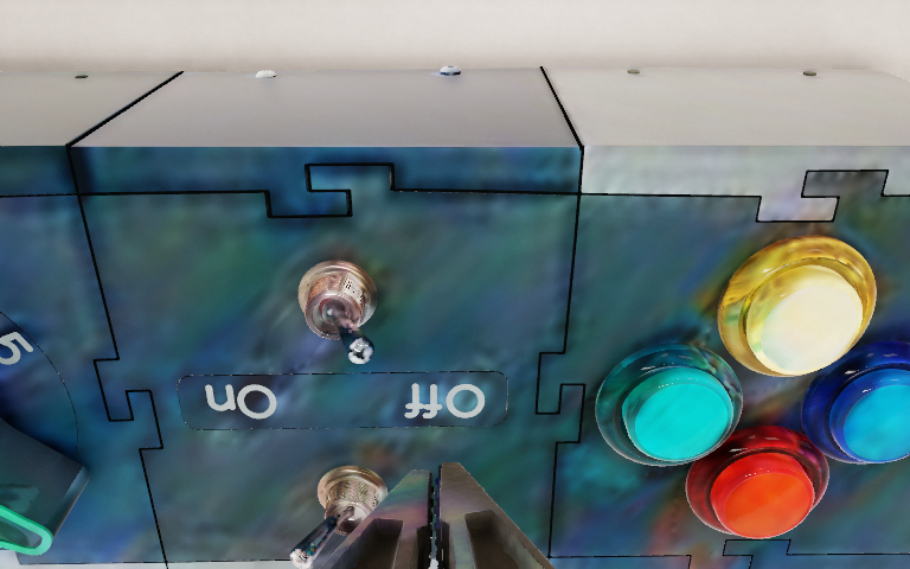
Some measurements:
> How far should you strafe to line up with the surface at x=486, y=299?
right by 1.0 cm
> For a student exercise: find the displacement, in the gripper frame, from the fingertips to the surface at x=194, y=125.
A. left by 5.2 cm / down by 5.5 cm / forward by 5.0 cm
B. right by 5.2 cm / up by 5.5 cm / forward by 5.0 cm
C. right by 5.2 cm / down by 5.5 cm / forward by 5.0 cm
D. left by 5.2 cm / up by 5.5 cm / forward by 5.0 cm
D
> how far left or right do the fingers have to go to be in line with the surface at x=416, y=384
left by 0.5 cm
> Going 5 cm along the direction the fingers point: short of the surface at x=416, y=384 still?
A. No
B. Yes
A
